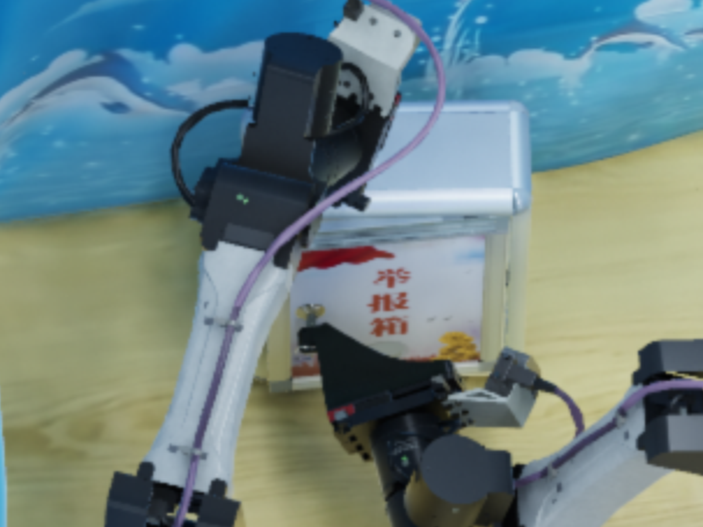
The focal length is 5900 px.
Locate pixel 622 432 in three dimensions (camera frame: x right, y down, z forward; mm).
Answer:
(197, 123, 4278)

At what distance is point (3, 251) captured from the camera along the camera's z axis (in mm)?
4690

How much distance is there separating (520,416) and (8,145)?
0.461 metres

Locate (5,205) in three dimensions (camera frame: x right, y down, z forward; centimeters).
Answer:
(-27.3, -4.6, 467.7)

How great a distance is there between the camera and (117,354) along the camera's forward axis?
4.648m

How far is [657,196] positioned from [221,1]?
0.502 meters

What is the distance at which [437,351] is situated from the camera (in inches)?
180.73

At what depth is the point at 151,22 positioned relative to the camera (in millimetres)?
4407

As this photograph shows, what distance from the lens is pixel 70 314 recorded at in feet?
15.302

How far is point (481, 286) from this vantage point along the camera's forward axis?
4504mm

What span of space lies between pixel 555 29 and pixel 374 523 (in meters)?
0.410

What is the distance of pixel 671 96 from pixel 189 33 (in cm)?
44.7

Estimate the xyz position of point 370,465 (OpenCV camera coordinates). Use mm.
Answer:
(14, 157, 4605)

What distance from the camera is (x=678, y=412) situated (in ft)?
13.919

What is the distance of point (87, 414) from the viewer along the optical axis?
4.623 m

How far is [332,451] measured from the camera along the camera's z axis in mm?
4610
